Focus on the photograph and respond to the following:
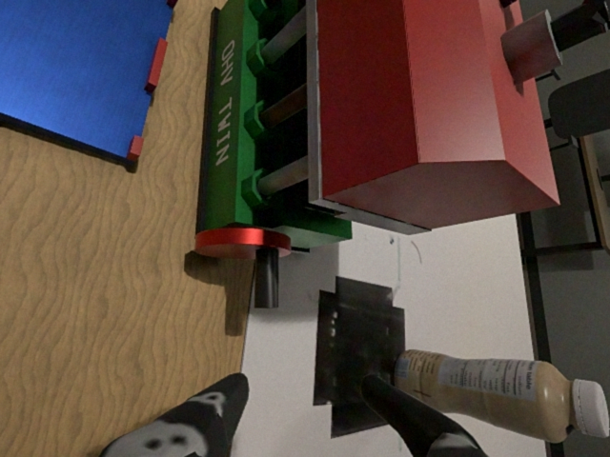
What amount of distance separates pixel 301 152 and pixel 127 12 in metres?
0.162

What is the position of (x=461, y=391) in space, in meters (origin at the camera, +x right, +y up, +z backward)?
(0.155, -0.162, -0.320)

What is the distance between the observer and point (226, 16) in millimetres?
276

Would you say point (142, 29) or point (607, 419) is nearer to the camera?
point (142, 29)

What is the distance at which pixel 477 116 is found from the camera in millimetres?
119

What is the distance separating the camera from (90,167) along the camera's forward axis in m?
0.209

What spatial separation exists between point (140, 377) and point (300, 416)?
0.145 m

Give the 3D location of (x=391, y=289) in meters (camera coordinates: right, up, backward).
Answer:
(0.109, -0.077, -0.408)

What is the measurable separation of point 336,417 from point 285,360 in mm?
86

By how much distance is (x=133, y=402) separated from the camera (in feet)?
0.661

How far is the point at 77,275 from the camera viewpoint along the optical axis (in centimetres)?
19.4

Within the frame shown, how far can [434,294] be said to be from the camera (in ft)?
1.571

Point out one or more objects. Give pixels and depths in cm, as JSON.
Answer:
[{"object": "straight rod", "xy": [286, 108], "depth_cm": 21.0}]

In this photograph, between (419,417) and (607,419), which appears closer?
(419,417)

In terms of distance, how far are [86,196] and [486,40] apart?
0.230 m

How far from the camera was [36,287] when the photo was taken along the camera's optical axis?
0.592ft

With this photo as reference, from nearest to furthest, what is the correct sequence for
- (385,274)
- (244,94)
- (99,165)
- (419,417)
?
(419,417)
(99,165)
(244,94)
(385,274)

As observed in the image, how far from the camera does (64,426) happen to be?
0.178 metres
